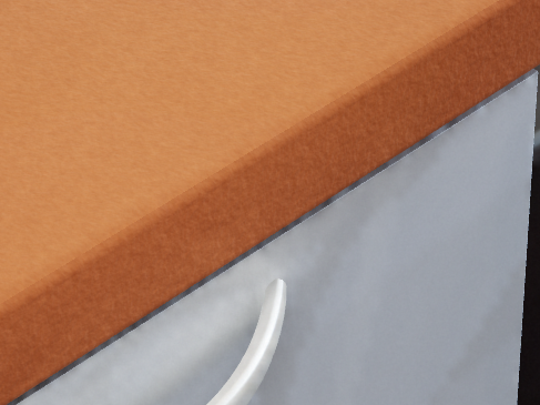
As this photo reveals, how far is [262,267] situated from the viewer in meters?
0.93

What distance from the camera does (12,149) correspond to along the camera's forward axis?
0.90 metres

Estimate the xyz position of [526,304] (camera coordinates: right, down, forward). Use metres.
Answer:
(0.094, 0.037, 1.199)

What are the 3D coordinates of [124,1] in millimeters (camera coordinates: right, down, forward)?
(-43, -59, 968)

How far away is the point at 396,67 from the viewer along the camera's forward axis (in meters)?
0.94

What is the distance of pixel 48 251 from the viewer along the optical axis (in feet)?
2.83

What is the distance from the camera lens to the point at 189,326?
91.5 cm

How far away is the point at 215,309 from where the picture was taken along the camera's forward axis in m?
0.92

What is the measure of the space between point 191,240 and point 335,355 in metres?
0.10

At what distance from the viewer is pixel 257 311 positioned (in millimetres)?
939

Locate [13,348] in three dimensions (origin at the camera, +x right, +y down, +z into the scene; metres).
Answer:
(-0.066, 0.038, 0.854)

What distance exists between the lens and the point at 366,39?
0.95 m

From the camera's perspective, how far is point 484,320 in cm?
104.2
